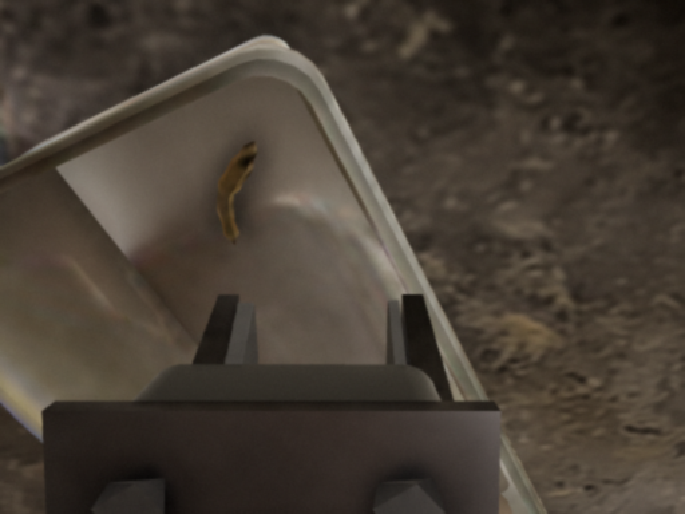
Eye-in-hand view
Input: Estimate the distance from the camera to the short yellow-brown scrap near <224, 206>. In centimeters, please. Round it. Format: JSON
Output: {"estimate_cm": 26}
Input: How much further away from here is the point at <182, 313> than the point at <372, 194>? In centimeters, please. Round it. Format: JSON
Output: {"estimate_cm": 11}
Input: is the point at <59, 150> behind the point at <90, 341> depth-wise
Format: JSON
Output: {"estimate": false}
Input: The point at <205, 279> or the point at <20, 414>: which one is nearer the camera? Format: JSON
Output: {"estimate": "point at <20, 414>"}
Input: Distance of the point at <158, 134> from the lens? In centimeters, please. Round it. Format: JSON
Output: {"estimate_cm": 25}
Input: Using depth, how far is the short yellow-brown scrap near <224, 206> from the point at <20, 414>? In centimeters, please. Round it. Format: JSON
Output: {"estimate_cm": 9}
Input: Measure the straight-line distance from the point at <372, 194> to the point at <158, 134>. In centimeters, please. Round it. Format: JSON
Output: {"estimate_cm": 10}
